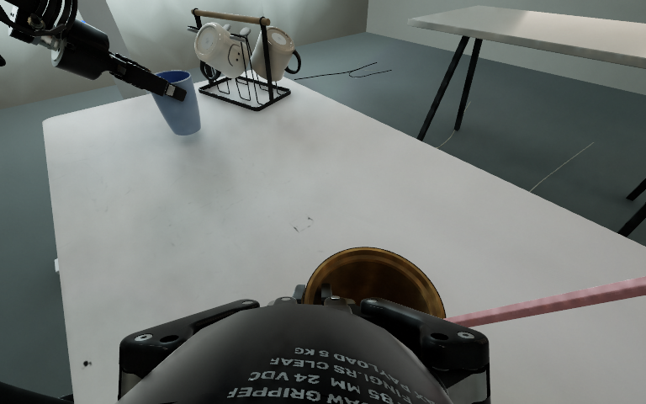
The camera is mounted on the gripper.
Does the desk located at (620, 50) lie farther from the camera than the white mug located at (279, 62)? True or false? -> true
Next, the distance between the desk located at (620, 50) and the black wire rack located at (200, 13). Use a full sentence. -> A straight line from the desk located at (620, 50) to the black wire rack located at (200, 13) would be 1336 millimeters long.
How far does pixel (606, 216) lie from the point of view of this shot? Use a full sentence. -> The depth of pixel (606, 216) is 1391 millimeters.
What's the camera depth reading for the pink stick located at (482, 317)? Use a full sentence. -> In this image, the depth of the pink stick located at (482, 317) is roughly 128 millimeters.
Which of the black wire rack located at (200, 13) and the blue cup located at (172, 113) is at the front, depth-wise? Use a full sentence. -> For the black wire rack located at (200, 13) versus the blue cup located at (172, 113), closer to the camera is the blue cup.
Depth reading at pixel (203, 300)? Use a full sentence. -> The camera sees pixel (203, 300) at a depth of 312 millimeters.
